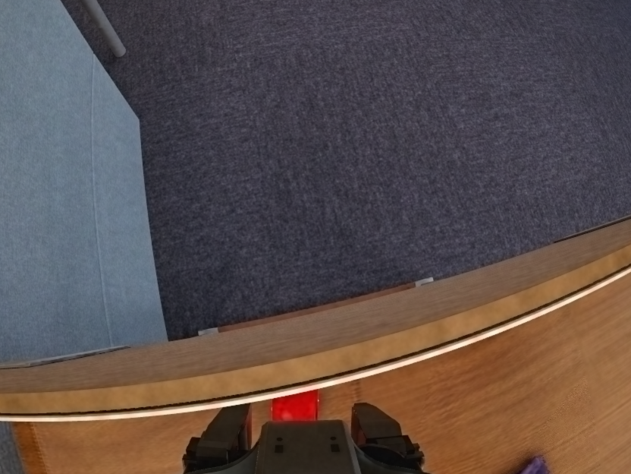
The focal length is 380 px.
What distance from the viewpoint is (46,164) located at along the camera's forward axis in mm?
455

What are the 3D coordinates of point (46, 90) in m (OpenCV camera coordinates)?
(-0.423, -0.228, 0.464)

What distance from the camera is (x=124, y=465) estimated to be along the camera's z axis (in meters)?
0.212

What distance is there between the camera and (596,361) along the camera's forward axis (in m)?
0.243

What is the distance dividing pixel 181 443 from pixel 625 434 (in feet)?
1.219

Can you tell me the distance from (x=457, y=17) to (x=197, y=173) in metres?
1.050

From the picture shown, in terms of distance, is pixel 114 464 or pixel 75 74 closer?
pixel 114 464

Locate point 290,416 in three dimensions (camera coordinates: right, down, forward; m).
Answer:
(-0.013, 0.101, 0.197)

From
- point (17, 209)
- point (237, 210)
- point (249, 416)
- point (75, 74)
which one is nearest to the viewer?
point (249, 416)

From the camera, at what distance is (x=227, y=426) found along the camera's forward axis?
146 millimetres

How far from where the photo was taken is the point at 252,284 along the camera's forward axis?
0.941m

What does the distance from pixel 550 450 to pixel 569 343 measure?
0.087 m

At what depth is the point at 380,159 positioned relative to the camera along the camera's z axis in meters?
1.021

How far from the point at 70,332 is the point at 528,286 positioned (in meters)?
0.564

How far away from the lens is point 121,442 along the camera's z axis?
8.46 inches

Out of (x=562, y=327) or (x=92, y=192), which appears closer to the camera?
(x=562, y=327)

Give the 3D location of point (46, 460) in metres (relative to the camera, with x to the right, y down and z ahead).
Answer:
(-0.202, 0.176, 0.205)

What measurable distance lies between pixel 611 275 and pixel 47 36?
2.392ft

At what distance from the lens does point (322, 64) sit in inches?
42.06

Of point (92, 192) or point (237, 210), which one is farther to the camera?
point (237, 210)

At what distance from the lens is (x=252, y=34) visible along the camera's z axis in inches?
42.44

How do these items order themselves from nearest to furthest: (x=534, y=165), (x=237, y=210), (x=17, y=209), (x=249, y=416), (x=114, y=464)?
(x=249, y=416) → (x=114, y=464) → (x=17, y=209) → (x=237, y=210) → (x=534, y=165)

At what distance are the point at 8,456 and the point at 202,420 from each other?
0.868ft
